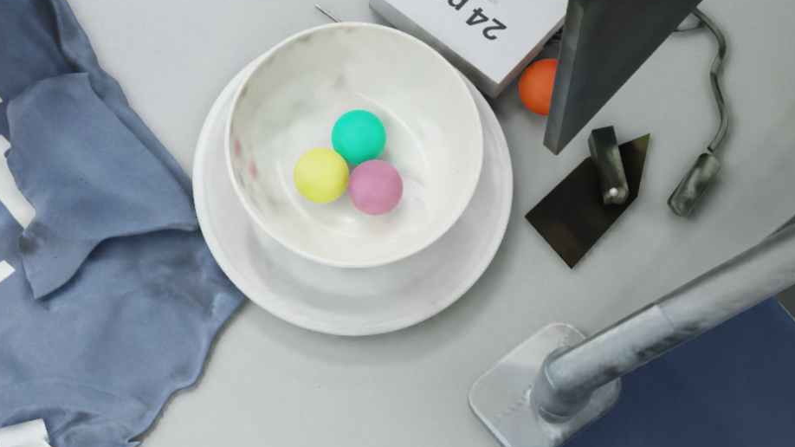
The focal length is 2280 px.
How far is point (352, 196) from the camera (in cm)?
159.5
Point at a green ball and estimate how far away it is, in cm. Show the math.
Position in the image: (367, 140)
Opposite edges: (332, 145), (384, 127)
Apparent size = sqrt((384 - 332)^2 + (145 - 127)^2) = 55 px
True size ≈ 3.9 cm
Depth = focal length * true size / apparent size = 2280 * 3.9 / 55 = 161.7 cm
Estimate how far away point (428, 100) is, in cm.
162.0
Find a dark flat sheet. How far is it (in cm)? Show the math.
Position in the image: (560, 210)
Opposite edges: (550, 245), (633, 139)
Apparent size = sqrt((633 - 550)^2 + (245 - 139)^2) = 135 px
True size ≈ 10.2 cm
Depth = focal length * true size / apparent size = 2280 * 10.2 / 135 = 172.3 cm
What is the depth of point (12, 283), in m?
1.601
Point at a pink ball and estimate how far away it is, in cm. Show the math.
Position in the image: (369, 178)
Opposite edges: (355, 207), (394, 168)
Apparent size = sqrt((394 - 355)^2 + (207 - 168)^2) = 55 px
True size ≈ 3.9 cm
Depth = focal length * true size / apparent size = 2280 * 3.9 / 55 = 161.7 cm
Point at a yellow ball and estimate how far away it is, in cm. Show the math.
Position in the image: (315, 169)
Opposite edges: (293, 175), (349, 175)
Apparent size = 349 - 293 = 56 px
True size ≈ 3.9 cm
Depth = focal length * true size / apparent size = 2280 * 3.9 / 56 = 158.8 cm
